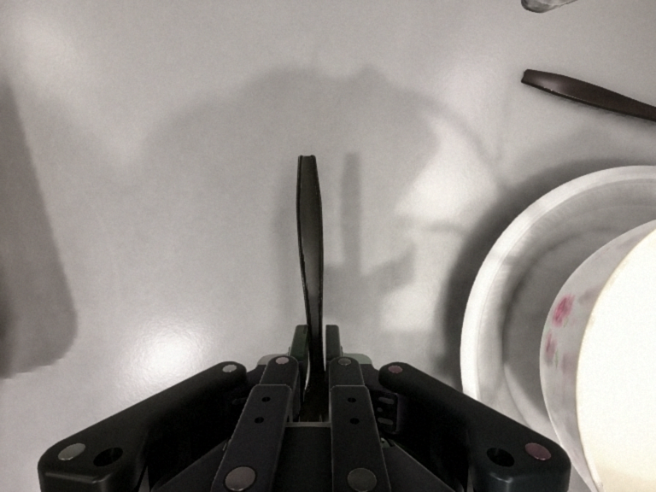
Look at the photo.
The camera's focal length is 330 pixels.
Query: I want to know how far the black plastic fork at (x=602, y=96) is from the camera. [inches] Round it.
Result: 8 inches.
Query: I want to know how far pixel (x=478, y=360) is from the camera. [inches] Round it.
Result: 7 inches.
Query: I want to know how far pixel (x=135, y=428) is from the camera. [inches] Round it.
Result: 3 inches.
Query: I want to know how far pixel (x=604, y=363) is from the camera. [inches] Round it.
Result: 8 inches.
